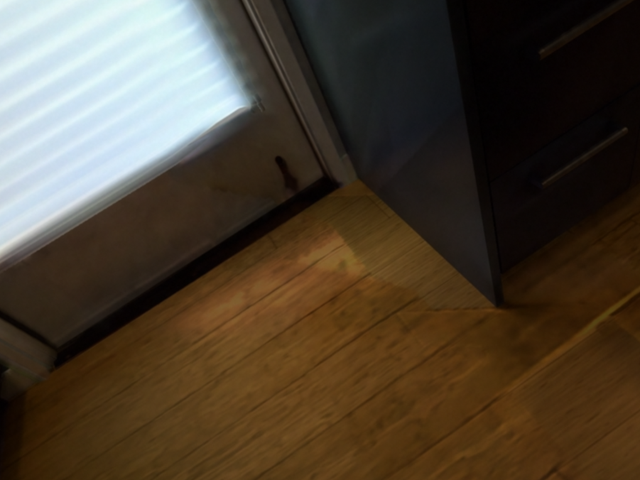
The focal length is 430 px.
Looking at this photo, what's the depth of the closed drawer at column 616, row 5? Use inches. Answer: 21.1 inches.
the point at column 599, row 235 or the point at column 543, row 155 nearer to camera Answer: The point at column 543, row 155.
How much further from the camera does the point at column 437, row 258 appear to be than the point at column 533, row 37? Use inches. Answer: 19.3 inches.
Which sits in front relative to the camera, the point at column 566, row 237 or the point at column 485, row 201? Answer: The point at column 485, row 201.
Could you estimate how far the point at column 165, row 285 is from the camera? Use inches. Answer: 53.0 inches.
